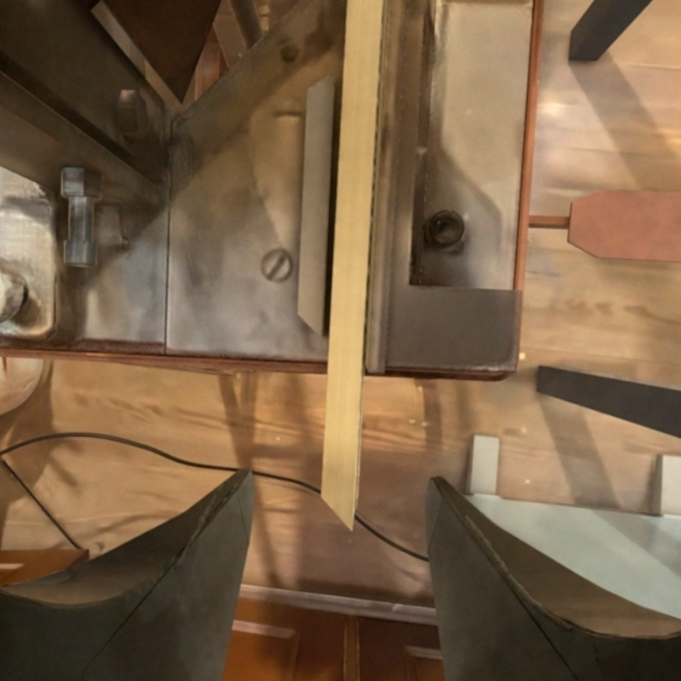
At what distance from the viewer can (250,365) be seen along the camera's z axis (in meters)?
0.230

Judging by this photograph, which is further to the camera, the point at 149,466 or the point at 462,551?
the point at 149,466

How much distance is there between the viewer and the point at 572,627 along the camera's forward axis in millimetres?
63

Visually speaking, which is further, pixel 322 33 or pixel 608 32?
pixel 608 32

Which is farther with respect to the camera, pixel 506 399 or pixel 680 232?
pixel 506 399

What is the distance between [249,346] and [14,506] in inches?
47.65

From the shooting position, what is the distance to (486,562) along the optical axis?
9.3 cm

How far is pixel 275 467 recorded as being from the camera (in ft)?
3.879

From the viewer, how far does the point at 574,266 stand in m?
1.166

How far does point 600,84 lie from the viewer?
116.0 cm

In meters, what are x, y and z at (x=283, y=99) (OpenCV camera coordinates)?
(-0.022, -0.091, 0.228)

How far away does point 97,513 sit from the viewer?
1.190 metres

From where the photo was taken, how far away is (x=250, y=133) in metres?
0.228

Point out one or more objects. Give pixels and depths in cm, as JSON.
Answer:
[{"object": "reddish foot pedal", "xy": [596, 220], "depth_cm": 75.3}, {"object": "pale wood strip", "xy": [362, 55], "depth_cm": 18.3}, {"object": "black power cord", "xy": [5, 451], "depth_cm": 87.5}]

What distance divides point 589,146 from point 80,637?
4.179 feet

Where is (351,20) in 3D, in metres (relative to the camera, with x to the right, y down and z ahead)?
(0.003, -0.095, 0.183)

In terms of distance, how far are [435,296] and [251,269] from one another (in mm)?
75

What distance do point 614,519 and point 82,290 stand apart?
1.055 meters
